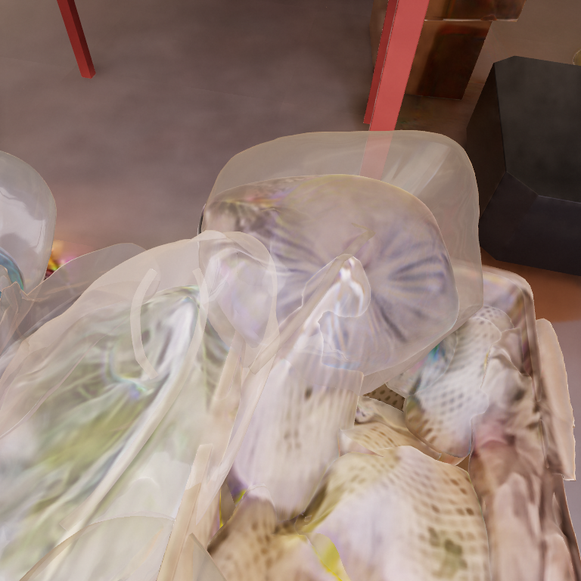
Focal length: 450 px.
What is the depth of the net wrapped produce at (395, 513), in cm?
56.0
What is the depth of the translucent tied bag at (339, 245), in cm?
55.6
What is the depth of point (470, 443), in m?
0.627
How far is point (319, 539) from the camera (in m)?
0.541
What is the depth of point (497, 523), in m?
0.507
